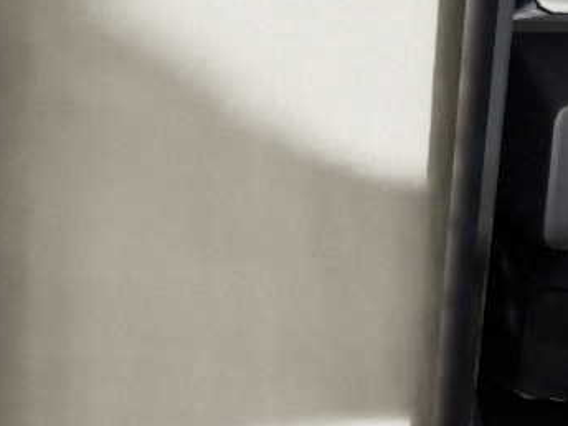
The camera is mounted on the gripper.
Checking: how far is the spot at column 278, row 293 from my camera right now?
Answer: approximately 10.6 centimeters
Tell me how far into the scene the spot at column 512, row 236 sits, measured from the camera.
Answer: approximately 9.5 centimeters
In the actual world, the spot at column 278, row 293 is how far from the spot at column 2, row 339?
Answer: approximately 3.0 centimeters
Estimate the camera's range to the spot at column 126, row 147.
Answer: approximately 10.0 centimeters
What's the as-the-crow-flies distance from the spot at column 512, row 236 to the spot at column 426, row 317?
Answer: approximately 1.6 centimeters
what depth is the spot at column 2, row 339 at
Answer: approximately 11.1 centimeters
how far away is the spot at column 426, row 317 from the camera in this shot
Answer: approximately 10.6 centimeters
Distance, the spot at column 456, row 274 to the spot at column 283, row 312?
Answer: approximately 2.3 centimeters
